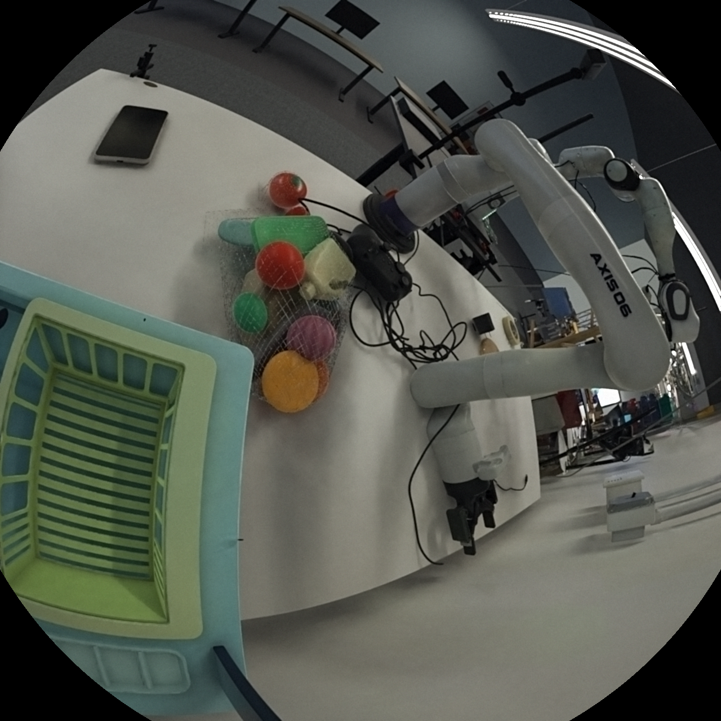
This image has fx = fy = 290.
How far away from the viewer does the toy dish rack seen at (184, 535) sit, in centimeters? -> Roughly 11.8 cm
Compute the depth of the red toy tomato seen at (303, 191) in camera coordinates. I need it in centimeters. -> Roughly 36.3 cm
The surface at (197, 543) — depth, in centimeters? -> Roughly 12.1 cm
I want to know how far the surface at (464, 347) is from the camera. I need it in centimeters. -> Roughly 66.1 cm
Tell me the distance between the camera and the smartphone seen at (141, 142). I need it in centimeters. -> Roughly 22.8 cm
Could you estimate how far the surface at (624, 287) is from the camera, in centimeters? -> Roughly 22.5 cm
